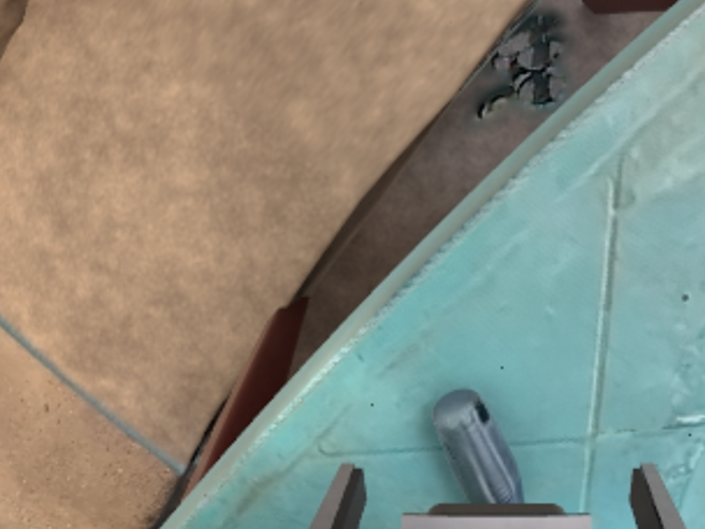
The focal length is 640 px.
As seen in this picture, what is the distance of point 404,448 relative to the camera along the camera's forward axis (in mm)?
273

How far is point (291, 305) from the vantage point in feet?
3.17

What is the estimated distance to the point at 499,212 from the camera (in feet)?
0.79

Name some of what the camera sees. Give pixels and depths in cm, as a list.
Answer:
- blue handled screwdriver [464,416]: 23.6 cm

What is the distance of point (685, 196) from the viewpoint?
0.23 m

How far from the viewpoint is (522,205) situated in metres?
0.24

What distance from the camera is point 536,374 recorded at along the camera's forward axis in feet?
0.84

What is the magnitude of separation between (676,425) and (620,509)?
0.171ft

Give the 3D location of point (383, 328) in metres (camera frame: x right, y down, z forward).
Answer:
(0.013, 0.026, 0.258)

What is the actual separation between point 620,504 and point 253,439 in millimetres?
178

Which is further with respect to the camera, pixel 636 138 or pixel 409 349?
pixel 409 349

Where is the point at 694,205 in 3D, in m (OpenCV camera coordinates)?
(0.134, -0.027, 0.229)

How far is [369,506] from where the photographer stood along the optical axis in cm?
28.5

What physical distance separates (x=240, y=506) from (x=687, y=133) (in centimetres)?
26.0

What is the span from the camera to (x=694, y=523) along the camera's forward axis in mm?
272

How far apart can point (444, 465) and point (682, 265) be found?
5.38 inches
